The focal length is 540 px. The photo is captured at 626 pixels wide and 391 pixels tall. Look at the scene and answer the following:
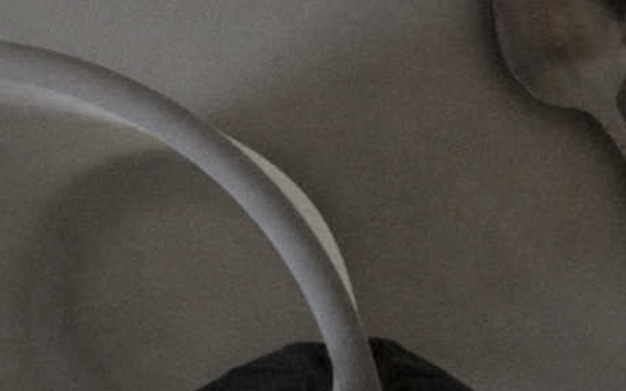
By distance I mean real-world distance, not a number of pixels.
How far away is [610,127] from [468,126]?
0.03 metres

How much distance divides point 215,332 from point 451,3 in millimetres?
100

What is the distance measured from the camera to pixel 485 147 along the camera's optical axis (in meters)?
0.13

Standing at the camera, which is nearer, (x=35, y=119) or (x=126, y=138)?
(x=35, y=119)

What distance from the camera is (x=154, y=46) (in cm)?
13.8

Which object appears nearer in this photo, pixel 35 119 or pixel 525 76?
pixel 35 119

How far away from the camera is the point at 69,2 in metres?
0.14

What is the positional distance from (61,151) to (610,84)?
4.74 inches

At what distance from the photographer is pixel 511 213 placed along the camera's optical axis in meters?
0.13

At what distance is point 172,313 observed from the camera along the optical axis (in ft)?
0.44

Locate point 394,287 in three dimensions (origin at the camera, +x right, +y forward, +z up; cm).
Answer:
(2.1, 13.8, -2.4)

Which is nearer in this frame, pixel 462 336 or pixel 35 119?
pixel 35 119

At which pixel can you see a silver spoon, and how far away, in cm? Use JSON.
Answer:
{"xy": [557, 12], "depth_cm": 12.5}

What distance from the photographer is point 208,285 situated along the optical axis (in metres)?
0.13

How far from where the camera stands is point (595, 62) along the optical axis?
127mm

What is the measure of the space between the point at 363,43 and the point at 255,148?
0.04 m

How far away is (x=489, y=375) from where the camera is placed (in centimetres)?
13.8

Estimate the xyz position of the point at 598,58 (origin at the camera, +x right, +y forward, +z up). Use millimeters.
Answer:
(67, 126, 32)
